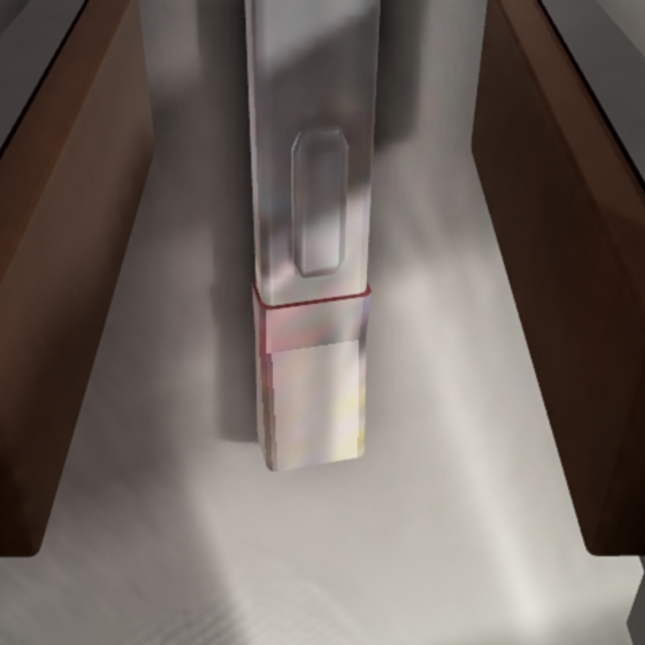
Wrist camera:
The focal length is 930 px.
Please estimate how far the craft knife lies ahead of the gripper tips along its pointing axis. Use centimetres.
0.7 cm

Q: lateral offset of the point at [354, 92] from the end effector's fingertips. Use centimetres.
right 0.4 cm

Forward distance along the approach axis, fingertips to the point at [293, 34]? Use centimetres.
0.6 cm

distance left right from fingers to the point at [266, 3]? Use centimetres.
left 0.4 cm

